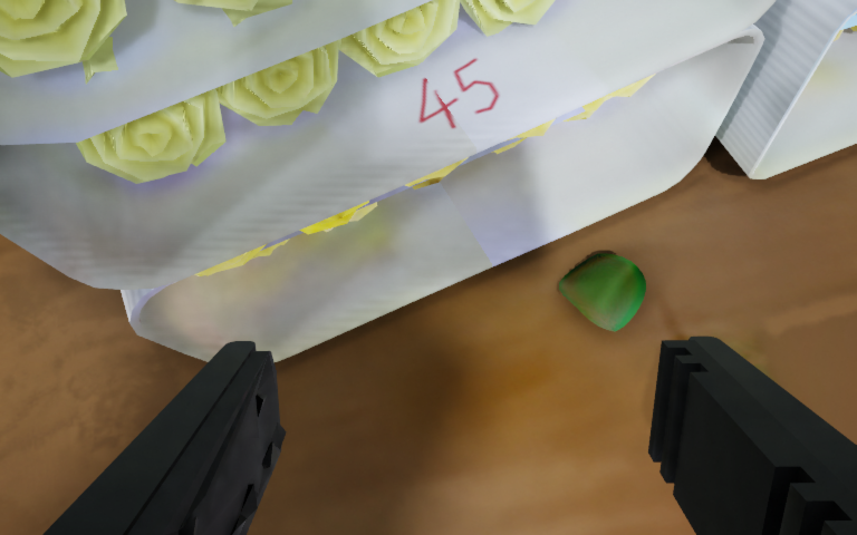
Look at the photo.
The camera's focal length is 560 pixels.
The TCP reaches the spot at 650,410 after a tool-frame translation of 71 millimeters right, 70 millimeters down and 109 millimeters forward.
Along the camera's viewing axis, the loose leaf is 205 millimeters out.
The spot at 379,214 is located 161 millimeters from the end effector's fingertips.
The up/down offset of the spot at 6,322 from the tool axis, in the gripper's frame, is 48 millimeters down.
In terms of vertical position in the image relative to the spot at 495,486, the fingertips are further up.
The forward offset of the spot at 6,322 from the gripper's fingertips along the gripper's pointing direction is 133 millimeters.
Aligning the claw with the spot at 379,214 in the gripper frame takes 26 millimeters left and 11 millimeters down.
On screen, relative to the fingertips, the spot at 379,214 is higher.
